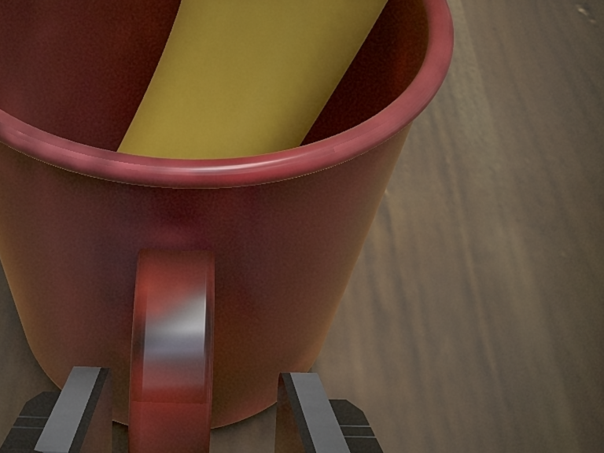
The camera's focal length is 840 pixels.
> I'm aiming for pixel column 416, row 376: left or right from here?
right
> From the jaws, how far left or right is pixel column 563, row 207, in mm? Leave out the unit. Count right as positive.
104
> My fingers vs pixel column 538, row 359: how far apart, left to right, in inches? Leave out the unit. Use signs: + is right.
3.2
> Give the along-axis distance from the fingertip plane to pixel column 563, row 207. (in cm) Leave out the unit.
9.3
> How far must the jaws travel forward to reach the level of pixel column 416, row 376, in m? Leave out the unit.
0.045
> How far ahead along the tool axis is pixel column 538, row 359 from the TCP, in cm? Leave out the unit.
5.0
